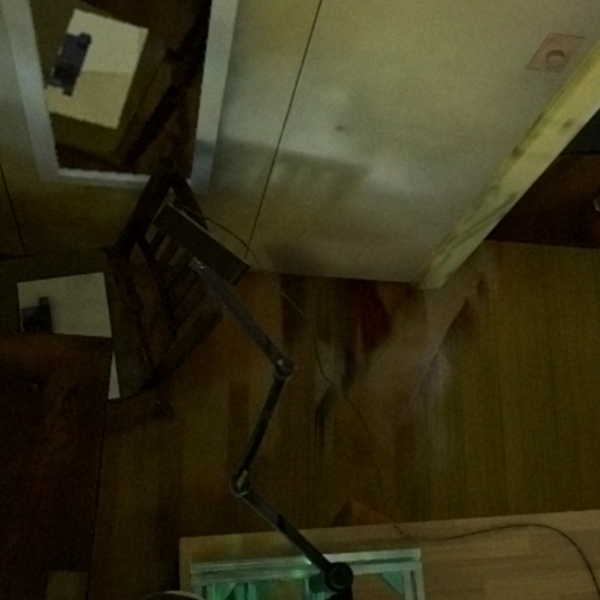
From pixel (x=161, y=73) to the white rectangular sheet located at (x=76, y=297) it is 0.66 m.
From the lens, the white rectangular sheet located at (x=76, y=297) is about 2.20 m away.
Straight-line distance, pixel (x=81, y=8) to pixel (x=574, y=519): 1.33 m.
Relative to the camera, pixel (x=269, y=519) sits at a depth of 1.57 m.
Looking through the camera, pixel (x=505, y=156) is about 2.07 m away.
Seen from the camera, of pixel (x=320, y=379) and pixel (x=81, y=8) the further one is pixel (x=320, y=379).
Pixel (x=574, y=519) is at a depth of 1.88 m.
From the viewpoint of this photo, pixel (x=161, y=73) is 1.76 m away.
